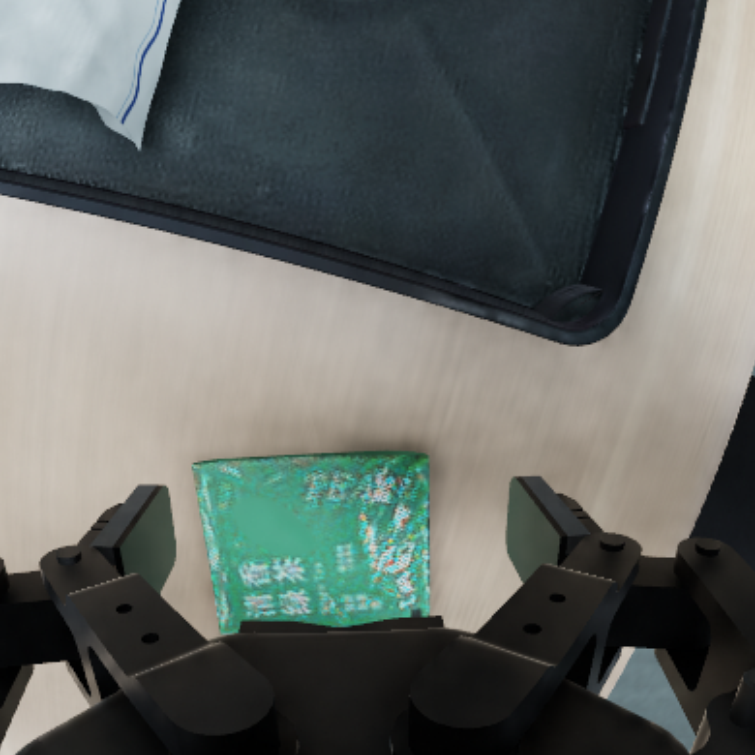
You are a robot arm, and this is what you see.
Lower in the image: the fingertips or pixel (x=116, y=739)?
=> pixel (x=116, y=739)
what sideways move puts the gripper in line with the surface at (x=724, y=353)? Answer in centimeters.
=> right by 17.6
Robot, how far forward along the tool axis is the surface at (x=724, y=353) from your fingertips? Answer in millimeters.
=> 93
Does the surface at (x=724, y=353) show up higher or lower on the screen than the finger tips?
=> higher
